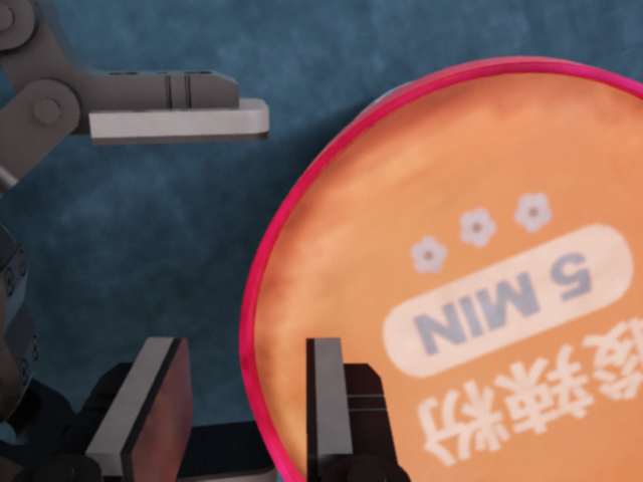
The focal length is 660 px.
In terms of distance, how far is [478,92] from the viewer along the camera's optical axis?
124mm

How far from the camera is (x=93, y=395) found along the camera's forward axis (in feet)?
0.380

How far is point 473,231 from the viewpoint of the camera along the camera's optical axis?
0.437 feet

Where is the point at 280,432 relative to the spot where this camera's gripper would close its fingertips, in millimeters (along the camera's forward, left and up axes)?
(22, -6, -13)

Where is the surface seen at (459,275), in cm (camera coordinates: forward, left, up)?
(13.6, -2.8, -0.7)

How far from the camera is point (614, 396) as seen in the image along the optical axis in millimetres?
147

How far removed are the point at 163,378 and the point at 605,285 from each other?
9.1 cm

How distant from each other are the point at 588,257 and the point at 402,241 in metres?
0.038

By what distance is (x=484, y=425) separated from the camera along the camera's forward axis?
14.9 centimetres

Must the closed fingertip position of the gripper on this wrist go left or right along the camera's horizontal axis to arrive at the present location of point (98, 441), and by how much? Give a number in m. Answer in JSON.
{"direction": "left", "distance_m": 0.018}

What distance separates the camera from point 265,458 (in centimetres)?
17.5

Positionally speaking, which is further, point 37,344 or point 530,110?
point 37,344

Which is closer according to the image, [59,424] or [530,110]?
[530,110]

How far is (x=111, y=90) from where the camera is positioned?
139 mm

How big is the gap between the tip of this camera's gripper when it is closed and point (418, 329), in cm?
3.9

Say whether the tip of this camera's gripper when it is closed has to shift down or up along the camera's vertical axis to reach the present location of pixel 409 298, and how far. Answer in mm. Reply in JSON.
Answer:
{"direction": "up", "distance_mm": 18}

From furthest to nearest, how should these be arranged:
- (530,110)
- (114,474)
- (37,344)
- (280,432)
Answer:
1. (37,344)
2. (280,432)
3. (530,110)
4. (114,474)

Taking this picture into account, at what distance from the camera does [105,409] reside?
112mm

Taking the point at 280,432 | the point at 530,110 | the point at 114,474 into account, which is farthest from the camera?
the point at 280,432

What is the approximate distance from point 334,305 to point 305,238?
0.016m

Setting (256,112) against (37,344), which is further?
(37,344)

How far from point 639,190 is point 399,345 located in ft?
0.188

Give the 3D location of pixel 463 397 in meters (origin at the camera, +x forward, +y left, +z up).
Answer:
(0.146, -0.031, -0.035)

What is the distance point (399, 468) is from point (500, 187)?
0.205ft

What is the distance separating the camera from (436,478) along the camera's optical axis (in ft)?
0.505

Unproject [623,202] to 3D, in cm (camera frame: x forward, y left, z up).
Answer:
(13.1, -6.0, 0.8)
